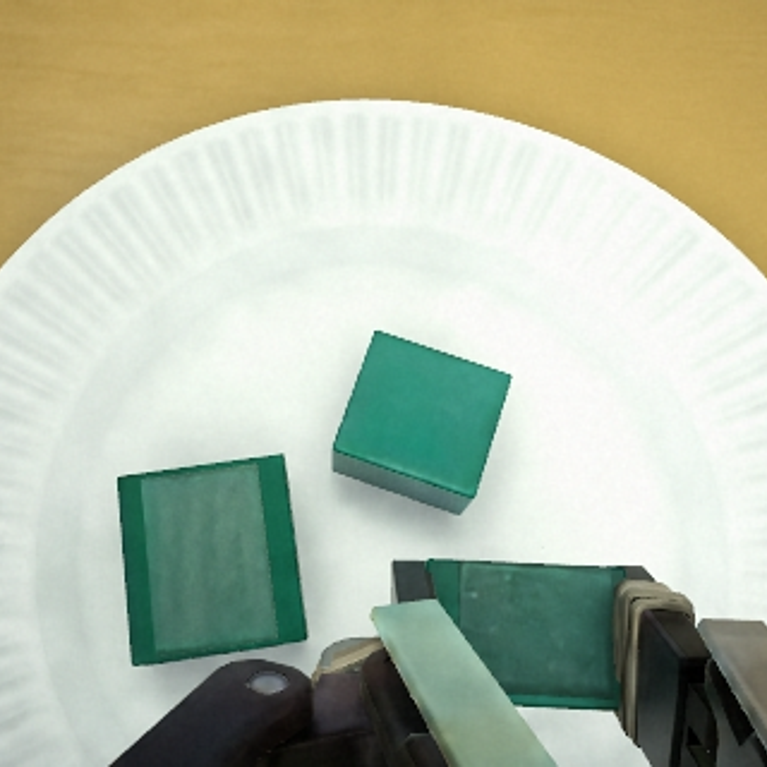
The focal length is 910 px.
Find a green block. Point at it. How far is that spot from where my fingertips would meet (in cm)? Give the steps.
Where the fingertips would meet: pixel (511, 612), depth: about 16.9 cm
Green block: pixel (427, 437), depth: about 20.5 cm
Forward = object depth - fingertip depth = 20.5 - 16.9 = 3.6 cm
Right of the fingertips: about -1.2 cm
Down from the fingertips: about -3.1 cm
Total distance = sqrt(forward^2 + right^2 + down^2) = sqrt(3.6^2 + (-1.2)^2 + (-3.1)^2) = 4.9 cm
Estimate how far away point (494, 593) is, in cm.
15.8
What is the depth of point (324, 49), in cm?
26.9
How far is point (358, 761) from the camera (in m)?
0.116
